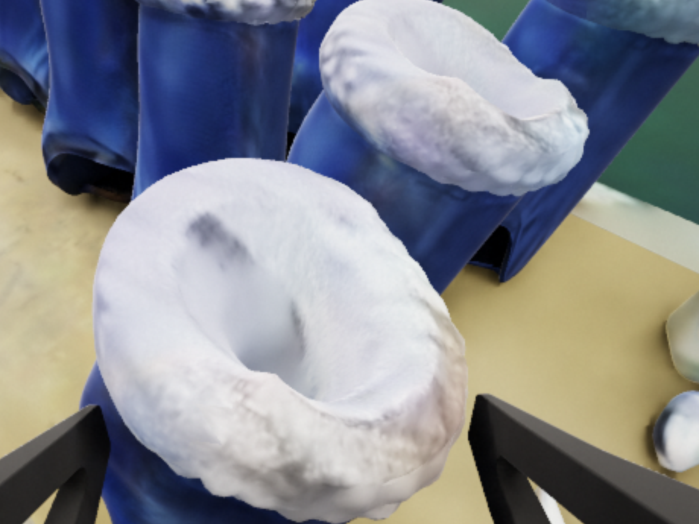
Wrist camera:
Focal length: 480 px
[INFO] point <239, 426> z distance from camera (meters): 0.077
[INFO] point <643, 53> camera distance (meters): 0.229
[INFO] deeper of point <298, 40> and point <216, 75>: point <298, 40>
